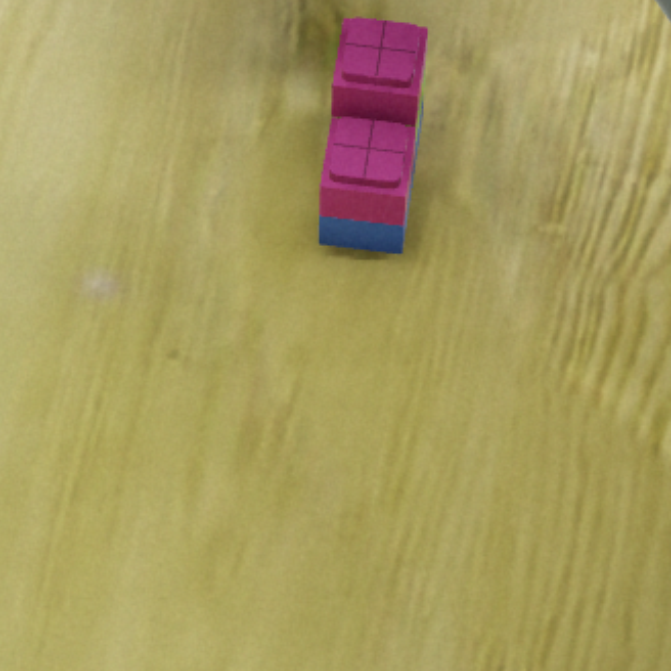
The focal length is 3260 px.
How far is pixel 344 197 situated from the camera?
1.20m

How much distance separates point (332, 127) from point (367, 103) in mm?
17

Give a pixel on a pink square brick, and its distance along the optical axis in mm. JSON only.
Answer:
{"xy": [361, 82], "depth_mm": 1195}

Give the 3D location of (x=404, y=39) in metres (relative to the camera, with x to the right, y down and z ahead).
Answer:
(0.025, -0.109, 1.200)

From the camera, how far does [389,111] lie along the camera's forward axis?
1.20 meters

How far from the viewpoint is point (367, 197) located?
1.20 m

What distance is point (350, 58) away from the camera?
119.5 cm

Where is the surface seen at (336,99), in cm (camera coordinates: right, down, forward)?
(0.0, -8.7, 120.1)

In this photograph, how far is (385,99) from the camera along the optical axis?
119.7 cm

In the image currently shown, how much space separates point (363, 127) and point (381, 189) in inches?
1.00

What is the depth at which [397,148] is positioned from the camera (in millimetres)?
1197

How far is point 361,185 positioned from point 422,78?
51mm

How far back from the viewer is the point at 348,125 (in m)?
1.20

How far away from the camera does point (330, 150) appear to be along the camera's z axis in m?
1.20
